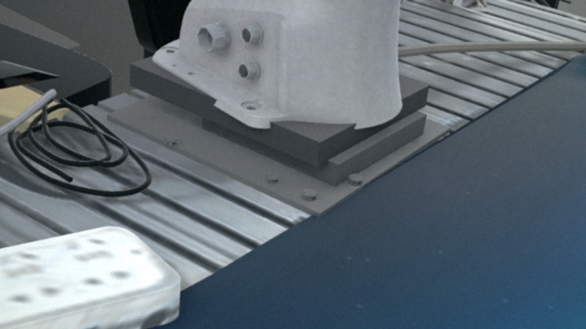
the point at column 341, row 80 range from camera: 0.721 metres.
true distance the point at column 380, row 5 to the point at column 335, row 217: 0.168 metres.
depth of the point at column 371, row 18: 0.711 metres.
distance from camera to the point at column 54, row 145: 0.736 metres.
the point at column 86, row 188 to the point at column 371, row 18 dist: 0.252 metres.
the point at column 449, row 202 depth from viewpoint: 0.728 metres.
